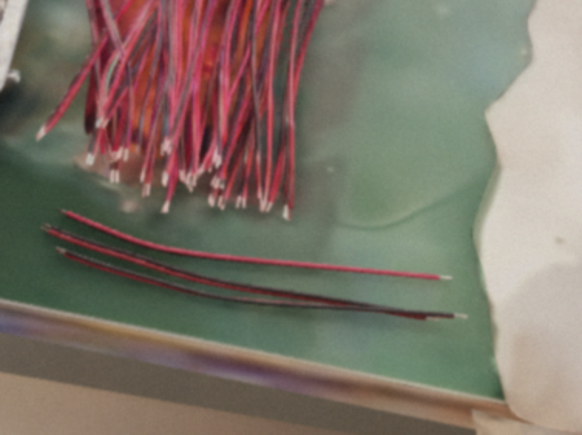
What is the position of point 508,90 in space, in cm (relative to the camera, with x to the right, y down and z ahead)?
(8.3, -4.9, 59.0)

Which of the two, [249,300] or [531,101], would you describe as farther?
[531,101]

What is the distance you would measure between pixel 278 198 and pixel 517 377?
106 mm

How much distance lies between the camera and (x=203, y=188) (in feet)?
1.810

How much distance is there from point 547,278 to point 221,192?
118 millimetres

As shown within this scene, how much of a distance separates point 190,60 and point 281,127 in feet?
0.136

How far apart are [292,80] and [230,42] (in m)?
0.028

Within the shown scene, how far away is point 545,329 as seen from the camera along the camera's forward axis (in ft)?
1.736

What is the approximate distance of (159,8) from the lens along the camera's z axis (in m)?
0.570

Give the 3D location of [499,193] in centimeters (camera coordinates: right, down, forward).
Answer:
(7.5, -0.9, 56.1)

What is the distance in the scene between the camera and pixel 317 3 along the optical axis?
0.606 meters

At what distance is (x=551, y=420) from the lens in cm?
50.9

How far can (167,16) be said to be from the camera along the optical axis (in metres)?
0.571

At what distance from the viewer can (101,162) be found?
554mm

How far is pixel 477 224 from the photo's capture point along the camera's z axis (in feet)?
1.812

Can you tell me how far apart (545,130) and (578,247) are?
53 mm

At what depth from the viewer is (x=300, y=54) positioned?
59.1 cm

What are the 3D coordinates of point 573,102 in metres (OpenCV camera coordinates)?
(0.107, -0.044, 0.590)

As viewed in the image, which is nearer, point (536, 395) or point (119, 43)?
point (536, 395)

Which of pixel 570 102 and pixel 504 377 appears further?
pixel 570 102
